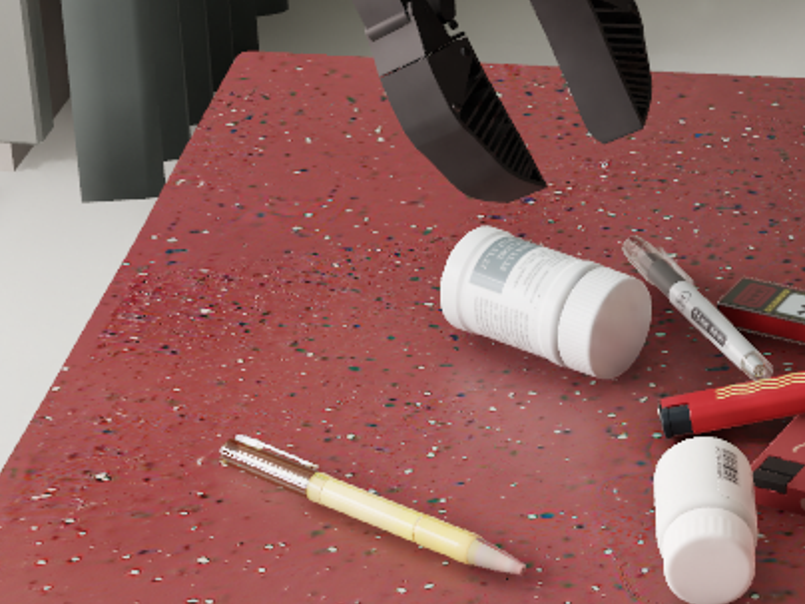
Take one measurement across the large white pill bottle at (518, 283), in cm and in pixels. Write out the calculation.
Real size ~ 3.9 cm
Edge pixels: (499, 340), (532, 243)
Size in pixels = sqrt((532 - 499)**2 + (340 - 243)**2) = 102 px
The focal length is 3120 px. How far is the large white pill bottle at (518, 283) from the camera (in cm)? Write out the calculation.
Depth = focal length * real size / size in pixels = 3120 * 3.9 / 102 = 119.3 cm
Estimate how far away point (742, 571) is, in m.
1.025
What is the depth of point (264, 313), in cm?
122.1
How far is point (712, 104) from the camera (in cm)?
136.5
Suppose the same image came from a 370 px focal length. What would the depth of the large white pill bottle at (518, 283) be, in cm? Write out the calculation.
Depth = focal length * real size / size in pixels = 370 * 3.9 / 102 = 14.1 cm
